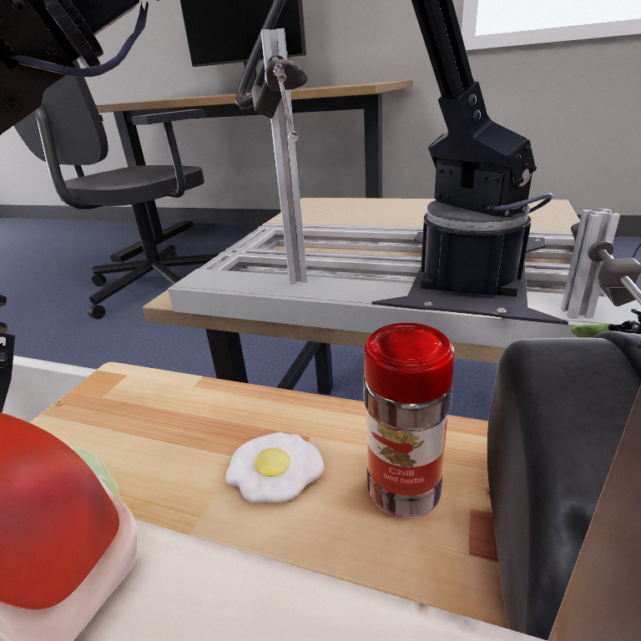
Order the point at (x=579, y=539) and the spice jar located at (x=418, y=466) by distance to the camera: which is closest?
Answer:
the point at (x=579, y=539)
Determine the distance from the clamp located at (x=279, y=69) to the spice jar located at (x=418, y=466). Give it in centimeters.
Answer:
roughly 29.0 centimeters
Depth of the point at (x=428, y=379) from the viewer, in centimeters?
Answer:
roughly 19.4 centimeters
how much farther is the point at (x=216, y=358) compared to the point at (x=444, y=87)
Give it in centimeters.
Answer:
roughly 30.7 centimeters
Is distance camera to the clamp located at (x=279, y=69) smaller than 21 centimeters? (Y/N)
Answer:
N
